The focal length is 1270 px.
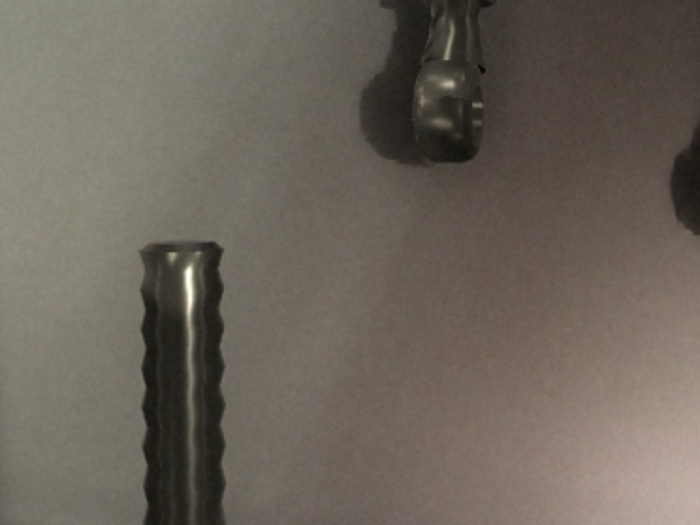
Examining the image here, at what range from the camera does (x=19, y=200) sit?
0.459 ft

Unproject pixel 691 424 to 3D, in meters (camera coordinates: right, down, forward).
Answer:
(0.037, 0.018, 0.144)

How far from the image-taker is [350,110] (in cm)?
14.4

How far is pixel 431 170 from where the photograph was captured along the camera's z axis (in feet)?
0.47

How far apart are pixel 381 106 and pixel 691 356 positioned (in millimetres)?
44

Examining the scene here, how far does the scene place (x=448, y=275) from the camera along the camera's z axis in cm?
14.3

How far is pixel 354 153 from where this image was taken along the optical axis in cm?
14.4

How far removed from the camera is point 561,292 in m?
0.14

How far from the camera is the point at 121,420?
0.14 m

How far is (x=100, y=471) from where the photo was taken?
0.14 metres

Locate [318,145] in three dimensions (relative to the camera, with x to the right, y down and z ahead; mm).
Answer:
(-4, -13, 143)

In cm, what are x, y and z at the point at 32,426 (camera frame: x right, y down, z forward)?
(-3.5, 1.8, 13.8)

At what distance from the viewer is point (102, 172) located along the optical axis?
5.55 inches
